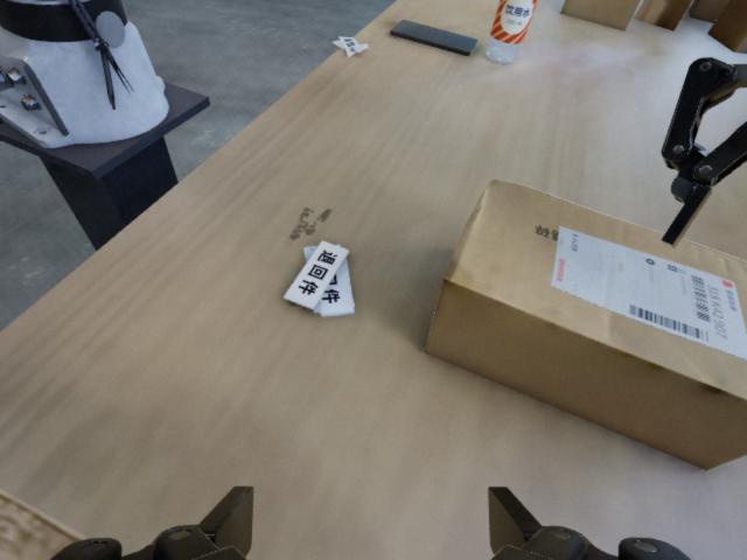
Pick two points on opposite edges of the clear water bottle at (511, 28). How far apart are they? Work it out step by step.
Actual size ≈ 6.2 cm
Opposite edges: (492, 23), (526, 33)
Size in pixels = √((526 - 492)² + (33 - 23)²) = 35 px
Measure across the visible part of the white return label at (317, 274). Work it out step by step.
Actual size ≈ 3.0 cm
Opposite edges: (304, 266), (330, 282)
Size in pixels = √((330 - 304)² + (282 - 266)²) = 31 px
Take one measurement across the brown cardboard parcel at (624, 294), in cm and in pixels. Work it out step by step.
Actual size ≈ 16.6 cm
Opposite edges: (574, 415), (652, 229)
Size in pixels = √((652 - 574)² + (415 - 229)²) = 202 px
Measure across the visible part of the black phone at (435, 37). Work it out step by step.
Actual size ≈ 16.2 cm
Opposite edges: (394, 26), (473, 48)
Size in pixels = √((473 - 394)² + (48 - 26)²) = 82 px
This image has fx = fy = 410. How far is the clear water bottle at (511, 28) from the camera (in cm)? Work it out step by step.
Distance = focal length · actual size / size in pixels = 410 · 6.2 / 35 = 72.6 cm
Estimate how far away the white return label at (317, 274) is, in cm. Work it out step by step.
Distance = focal length · actual size / size in pixels = 410 · 3.0 / 31 = 39.7 cm
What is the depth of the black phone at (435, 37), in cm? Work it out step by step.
Distance = focal length · actual size / size in pixels = 410 · 16.2 / 82 = 81.0 cm
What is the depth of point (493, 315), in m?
0.292
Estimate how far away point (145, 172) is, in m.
0.598
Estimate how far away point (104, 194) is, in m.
0.562
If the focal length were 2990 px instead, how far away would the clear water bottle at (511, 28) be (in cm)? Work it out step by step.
Distance = focal length · actual size / size in pixels = 2990 · 6.2 / 35 = 529.7 cm
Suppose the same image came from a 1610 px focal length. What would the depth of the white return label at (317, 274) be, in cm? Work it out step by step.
Distance = focal length · actual size / size in pixels = 1610 · 3.0 / 31 = 155.8 cm
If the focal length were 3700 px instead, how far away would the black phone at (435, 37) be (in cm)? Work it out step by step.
Distance = focal length · actual size / size in pixels = 3700 · 16.2 / 82 = 731.0 cm
